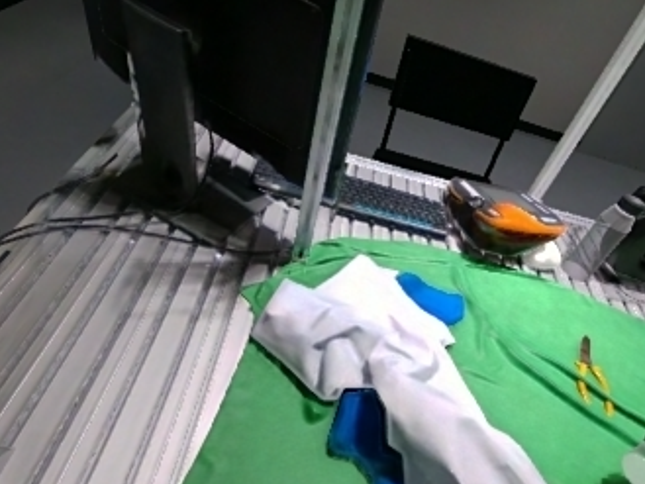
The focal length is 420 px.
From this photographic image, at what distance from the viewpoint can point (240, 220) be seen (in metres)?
0.837

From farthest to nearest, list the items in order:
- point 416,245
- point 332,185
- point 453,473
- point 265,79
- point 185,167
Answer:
point 416,245
point 185,167
point 332,185
point 265,79
point 453,473

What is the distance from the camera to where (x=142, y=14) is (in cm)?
67.8

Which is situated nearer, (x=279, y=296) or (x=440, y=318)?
(x=279, y=296)

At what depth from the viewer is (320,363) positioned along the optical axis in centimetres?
58.6

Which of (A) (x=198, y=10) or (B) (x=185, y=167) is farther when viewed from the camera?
(B) (x=185, y=167)

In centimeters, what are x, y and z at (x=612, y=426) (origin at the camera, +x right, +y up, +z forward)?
(49.3, -31.3, 60.4)

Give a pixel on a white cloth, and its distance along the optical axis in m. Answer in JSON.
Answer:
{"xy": [465, 467], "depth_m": 0.471}

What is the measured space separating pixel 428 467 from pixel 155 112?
0.691 metres

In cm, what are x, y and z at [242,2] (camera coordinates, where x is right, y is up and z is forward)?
(-9.5, 30.7, 62.2)

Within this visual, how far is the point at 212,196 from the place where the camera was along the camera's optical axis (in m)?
0.875

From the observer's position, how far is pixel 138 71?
74.4 cm

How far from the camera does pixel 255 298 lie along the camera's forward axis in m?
0.703

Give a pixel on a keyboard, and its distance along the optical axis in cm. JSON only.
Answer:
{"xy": [353, 196], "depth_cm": 95.2}

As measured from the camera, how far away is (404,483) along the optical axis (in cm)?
48.7

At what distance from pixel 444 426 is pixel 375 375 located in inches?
4.65

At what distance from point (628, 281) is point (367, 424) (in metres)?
0.812

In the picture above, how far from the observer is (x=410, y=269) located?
2.701 ft

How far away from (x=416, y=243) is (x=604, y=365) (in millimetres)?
450
